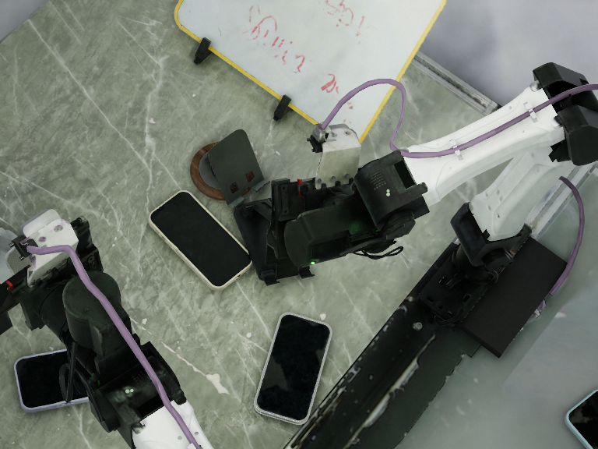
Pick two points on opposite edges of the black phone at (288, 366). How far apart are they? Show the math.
True span ≈ 7.6 cm
Endpoints: (266, 360), (320, 376)
Span in the image = √((320 − 266)² + (376 − 360)²) = 56 px
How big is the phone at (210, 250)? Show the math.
True span ≈ 15.3 cm
Endpoints: (164, 202), (237, 278)
Span in the image = √((237 − 164)² + (278 − 202)²) = 105 px
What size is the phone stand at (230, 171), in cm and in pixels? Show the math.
True span ≈ 9.4 cm
Endpoints: (197, 188), (256, 159)
Span in the image = √((256 − 197)² + (188 − 159)²) = 66 px
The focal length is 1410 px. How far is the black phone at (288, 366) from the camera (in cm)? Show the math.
Depth = focal length × true span / span in the image = 1410 × 7.6 / 56 = 191.4 cm
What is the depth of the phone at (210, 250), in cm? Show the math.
Depth = focal length × true span / span in the image = 1410 × 15.3 / 105 = 205.5 cm
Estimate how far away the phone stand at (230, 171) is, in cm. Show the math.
Depth = focal length × true span / span in the image = 1410 × 9.4 / 66 = 200.8 cm
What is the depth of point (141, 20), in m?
2.14
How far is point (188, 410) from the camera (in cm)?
141.4
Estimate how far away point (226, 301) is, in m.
1.95
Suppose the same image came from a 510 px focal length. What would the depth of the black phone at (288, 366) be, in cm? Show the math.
Depth = focal length × true span / span in the image = 510 × 7.6 / 56 = 69.2 cm
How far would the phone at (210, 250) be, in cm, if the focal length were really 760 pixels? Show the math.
Depth = focal length × true span / span in the image = 760 × 15.3 / 105 = 110.7 cm
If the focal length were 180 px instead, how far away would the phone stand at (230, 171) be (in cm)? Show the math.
Depth = focal length × true span / span in the image = 180 × 9.4 / 66 = 25.6 cm
